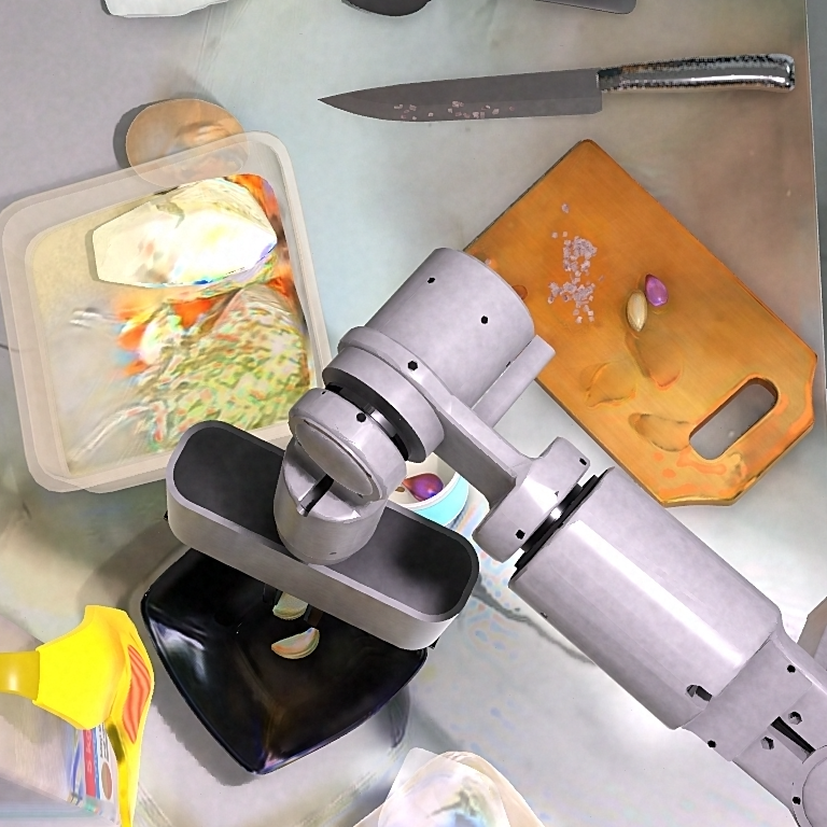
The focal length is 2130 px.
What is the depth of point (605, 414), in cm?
131.5
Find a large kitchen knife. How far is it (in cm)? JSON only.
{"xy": [538, 100], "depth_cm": 139.1}
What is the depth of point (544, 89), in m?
1.392
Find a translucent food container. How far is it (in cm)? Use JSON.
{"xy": [86, 198], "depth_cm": 135.8}
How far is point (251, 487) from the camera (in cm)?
106.2
